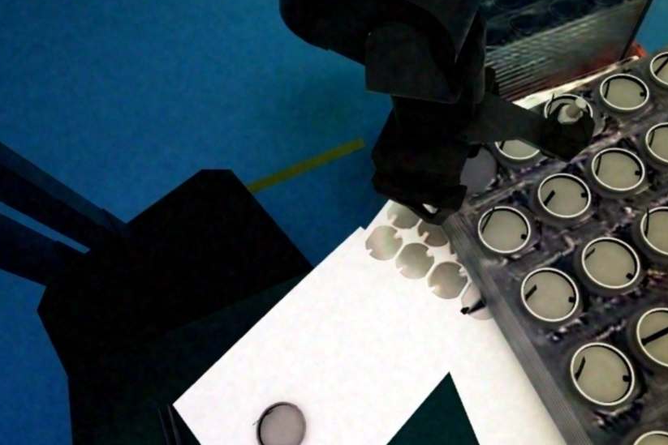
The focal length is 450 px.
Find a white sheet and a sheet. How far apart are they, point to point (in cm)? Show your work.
White sheet: at (505, 404), depth ≈ 42.6 cm
Sheet: at (399, 267), depth ≈ 49.5 cm
Gap across the image ≈ 15.8 cm
Depth gap = 49.5 - 42.6 = 6.9 cm
Straight-line distance = sqrt(gap across the image^2 + depth gap^2) = sqrt(15.8^2 + 6.9^2) = 17.2 cm
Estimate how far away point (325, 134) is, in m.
1.591
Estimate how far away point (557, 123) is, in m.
0.282
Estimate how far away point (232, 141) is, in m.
1.625
